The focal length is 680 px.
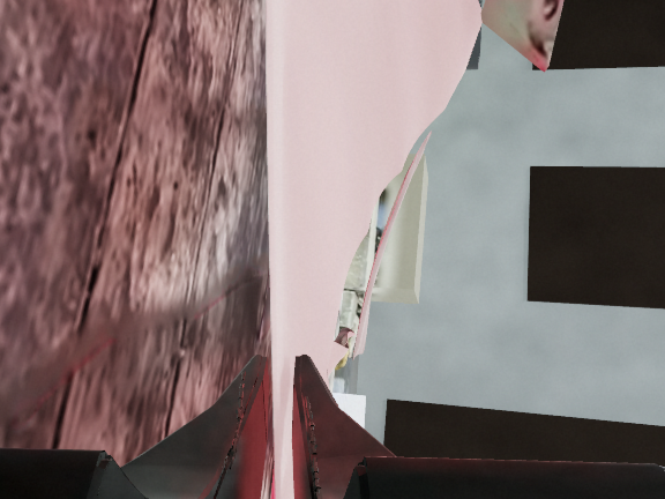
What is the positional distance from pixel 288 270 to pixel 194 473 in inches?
2.70

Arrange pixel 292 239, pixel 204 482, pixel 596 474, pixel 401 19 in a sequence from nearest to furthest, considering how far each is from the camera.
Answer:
pixel 596 474 → pixel 204 482 → pixel 292 239 → pixel 401 19

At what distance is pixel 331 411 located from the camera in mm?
108

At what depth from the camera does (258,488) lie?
131 millimetres

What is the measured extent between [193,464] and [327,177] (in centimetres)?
10.8

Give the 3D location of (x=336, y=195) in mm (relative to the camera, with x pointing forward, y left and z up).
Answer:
(190, -1, 15)

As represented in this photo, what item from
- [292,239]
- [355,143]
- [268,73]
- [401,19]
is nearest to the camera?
[268,73]

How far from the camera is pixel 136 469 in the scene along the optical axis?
0.083m

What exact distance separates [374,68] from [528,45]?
10.8cm

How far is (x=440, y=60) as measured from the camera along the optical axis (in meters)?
0.295

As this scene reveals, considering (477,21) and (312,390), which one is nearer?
(312,390)

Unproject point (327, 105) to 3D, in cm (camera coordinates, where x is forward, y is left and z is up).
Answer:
(18.1, 0.1, 3.8)

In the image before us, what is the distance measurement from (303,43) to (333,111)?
29 mm

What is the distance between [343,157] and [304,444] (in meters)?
0.115

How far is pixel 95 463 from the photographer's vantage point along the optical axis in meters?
0.037

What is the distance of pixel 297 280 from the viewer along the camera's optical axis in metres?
0.159

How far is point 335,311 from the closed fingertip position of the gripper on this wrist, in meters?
0.051

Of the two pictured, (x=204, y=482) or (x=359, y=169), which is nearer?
(x=204, y=482)

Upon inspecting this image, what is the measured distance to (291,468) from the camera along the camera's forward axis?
18.7 cm

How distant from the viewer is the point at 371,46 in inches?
8.92

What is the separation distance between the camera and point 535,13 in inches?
11.80

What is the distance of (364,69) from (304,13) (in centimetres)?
6.1

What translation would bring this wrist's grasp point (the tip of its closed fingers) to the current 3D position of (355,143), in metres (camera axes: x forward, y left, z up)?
(0.063, -0.018, 0.053)

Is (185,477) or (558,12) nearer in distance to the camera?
(185,477)

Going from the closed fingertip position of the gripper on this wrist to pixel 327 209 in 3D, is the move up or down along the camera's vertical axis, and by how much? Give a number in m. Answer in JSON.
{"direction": "up", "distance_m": 0.032}

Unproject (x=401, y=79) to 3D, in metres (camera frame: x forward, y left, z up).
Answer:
(0.259, -0.026, 0.064)

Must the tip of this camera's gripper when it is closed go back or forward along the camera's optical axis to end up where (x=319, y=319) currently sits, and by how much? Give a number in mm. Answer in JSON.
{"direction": "forward", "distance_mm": 35}
